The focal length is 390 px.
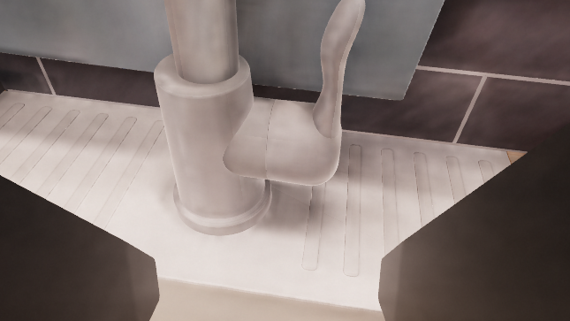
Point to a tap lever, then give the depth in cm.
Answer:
(311, 136), 15.1 cm

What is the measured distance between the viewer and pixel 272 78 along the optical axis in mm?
186

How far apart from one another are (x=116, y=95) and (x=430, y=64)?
0.621 feet

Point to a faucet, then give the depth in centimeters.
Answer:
[197,2], 12.3 centimeters

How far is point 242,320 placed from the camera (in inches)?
7.46

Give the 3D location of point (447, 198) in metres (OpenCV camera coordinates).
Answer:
(0.086, 0.020, 0.205)

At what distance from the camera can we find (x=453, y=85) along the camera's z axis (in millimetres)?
209

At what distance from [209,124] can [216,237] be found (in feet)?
0.205

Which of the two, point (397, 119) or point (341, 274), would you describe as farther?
point (397, 119)

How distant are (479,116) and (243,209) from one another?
5.62 inches

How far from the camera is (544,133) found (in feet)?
0.727

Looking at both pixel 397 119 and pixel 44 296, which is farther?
pixel 397 119

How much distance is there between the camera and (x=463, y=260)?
52 mm

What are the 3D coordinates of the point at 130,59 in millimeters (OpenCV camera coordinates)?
(-75, -49, 190)

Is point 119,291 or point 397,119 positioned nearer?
point 119,291

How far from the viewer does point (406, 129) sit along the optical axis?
234mm

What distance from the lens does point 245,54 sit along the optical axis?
0.583 feet

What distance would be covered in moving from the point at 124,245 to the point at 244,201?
10.4 centimetres

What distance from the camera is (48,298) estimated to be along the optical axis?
0.053 m
